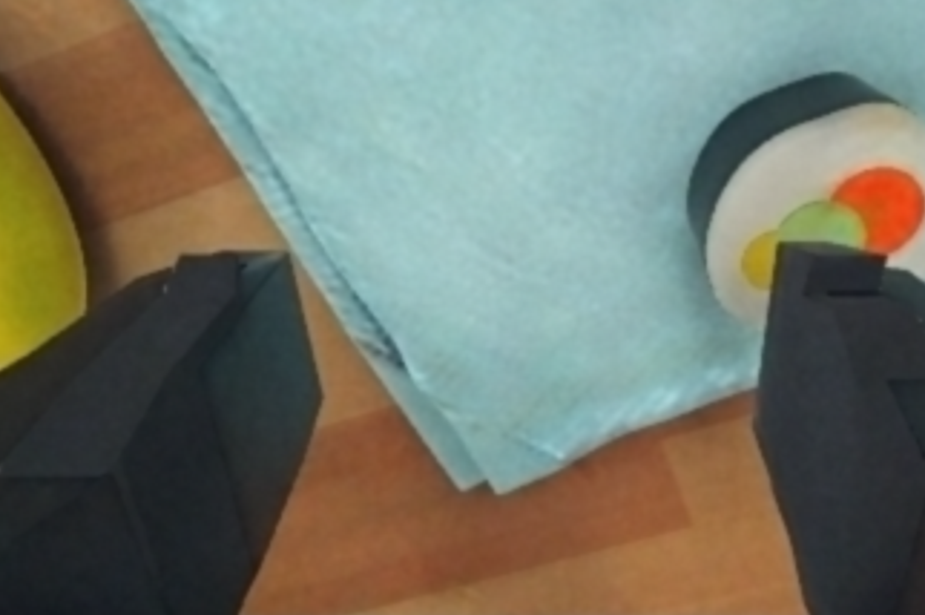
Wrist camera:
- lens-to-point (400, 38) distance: 110 mm
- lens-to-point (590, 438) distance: 147 mm
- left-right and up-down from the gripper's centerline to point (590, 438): Right 8 mm, down 57 mm
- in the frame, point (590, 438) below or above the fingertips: Below
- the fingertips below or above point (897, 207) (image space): Below
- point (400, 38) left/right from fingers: Left 23 mm
